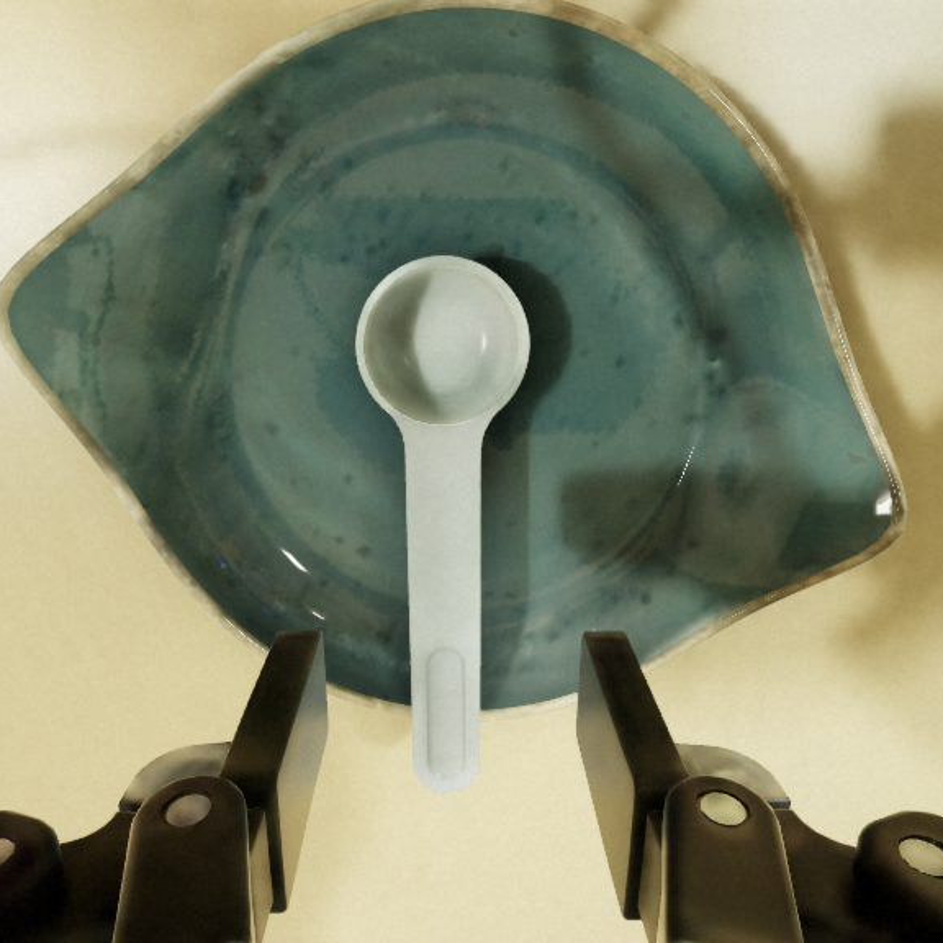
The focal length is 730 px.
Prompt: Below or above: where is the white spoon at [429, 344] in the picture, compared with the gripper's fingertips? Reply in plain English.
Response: The white spoon at [429, 344] appears above the gripper's fingertips in the picture.

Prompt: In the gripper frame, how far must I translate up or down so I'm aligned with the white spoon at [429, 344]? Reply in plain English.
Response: The white spoon is 46 mm up.

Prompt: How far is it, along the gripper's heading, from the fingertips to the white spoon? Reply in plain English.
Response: It's 89 mm.

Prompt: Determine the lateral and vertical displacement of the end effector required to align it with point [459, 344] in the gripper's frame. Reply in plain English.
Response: Correction is 3 mm to the right and 46 mm up.

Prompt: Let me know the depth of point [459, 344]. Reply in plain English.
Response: 198 mm, roughly.

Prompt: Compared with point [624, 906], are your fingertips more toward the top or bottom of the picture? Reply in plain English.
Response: The fingertips are nearer the top of the picture than point [624, 906].

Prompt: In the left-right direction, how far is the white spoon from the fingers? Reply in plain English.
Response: Best guess: 5 mm to the left.

